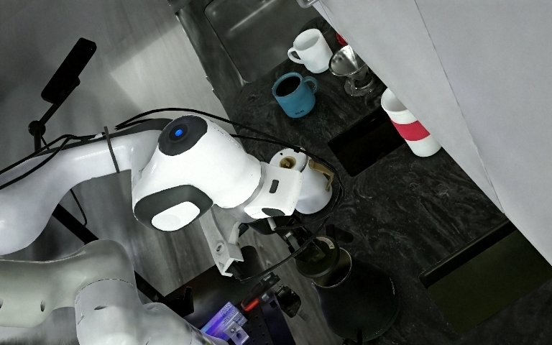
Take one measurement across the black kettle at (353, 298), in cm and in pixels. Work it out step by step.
Physical size ≈ 14.4 cm
Edges: (328, 327), (380, 268)
Size in pixels = √((380 − 328)² + (327 − 268)²) = 79 px
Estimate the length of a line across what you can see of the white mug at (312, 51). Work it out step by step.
Physical size ≈ 9.0 cm
Edges: (304, 65), (322, 35)
Size in pixels = √((322 − 304)² + (65 − 35)²) = 35 px
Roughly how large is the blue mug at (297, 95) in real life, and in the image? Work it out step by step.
Physical size ≈ 10.9 cm
Edges: (272, 89), (315, 100)
Size in pixels = √((315 − 272)² + (100 − 89)²) = 44 px
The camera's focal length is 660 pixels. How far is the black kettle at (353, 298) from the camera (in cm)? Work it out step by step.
Distance = focal length × physical size ÷ size in pixels = 660 × 14.4 ÷ 79 = 120.3 cm
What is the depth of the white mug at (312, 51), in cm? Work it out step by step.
Distance = focal length × physical size ÷ size in pixels = 660 × 9.0 ÷ 35 = 169.7 cm
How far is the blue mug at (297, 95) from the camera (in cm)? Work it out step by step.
Distance = focal length × physical size ÷ size in pixels = 660 × 10.9 ÷ 44 = 163.5 cm
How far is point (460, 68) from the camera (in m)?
0.497
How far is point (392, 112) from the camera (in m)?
1.279
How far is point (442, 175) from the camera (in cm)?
133.5
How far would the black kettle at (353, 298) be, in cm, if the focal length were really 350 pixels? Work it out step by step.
Distance = focal length × physical size ÷ size in pixels = 350 × 14.4 ÷ 79 = 63.8 cm
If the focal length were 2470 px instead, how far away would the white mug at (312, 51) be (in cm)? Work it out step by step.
Distance = focal length × physical size ÷ size in pixels = 2470 × 9.0 ÷ 35 = 635.1 cm
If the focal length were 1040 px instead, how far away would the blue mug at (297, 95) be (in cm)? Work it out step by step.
Distance = focal length × physical size ÷ size in pixels = 1040 × 10.9 ÷ 44 = 257.6 cm
